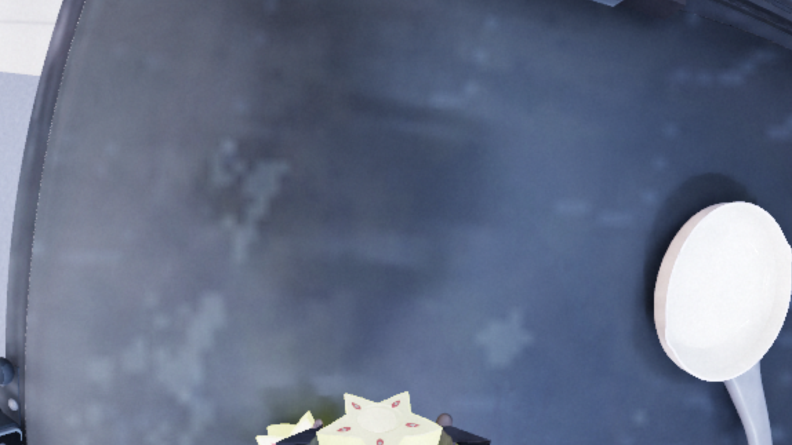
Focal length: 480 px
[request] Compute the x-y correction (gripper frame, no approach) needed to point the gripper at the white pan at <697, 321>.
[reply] Move the gripper 0.215 m right and 0.019 m up.
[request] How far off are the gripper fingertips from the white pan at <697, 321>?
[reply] About 0.229 m from the white pan at <697, 321>.
